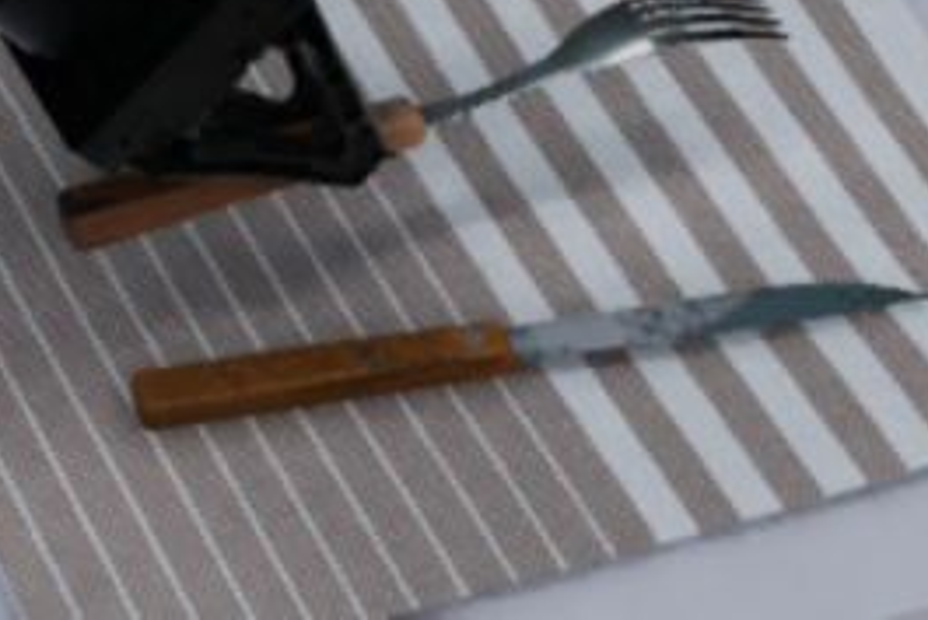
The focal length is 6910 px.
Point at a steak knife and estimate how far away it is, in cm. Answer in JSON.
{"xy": [453, 359], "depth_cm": 174.1}
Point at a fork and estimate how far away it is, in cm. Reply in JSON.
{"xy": [604, 33], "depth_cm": 176.6}
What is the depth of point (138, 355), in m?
1.756
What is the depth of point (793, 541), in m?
1.709
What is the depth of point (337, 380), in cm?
173.6
